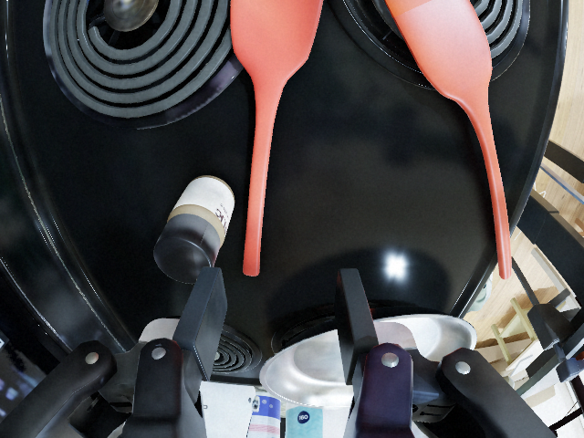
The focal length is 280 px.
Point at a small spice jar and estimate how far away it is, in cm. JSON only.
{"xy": [210, 203], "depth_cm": 18.7}
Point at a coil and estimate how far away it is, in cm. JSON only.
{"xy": [131, 13], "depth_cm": 13.6}
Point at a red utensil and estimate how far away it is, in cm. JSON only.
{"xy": [442, 29], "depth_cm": 13.5}
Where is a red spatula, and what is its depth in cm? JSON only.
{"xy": [291, 32], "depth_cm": 14.9}
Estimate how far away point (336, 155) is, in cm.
21.3
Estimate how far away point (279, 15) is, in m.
0.142
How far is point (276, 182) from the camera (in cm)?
22.7
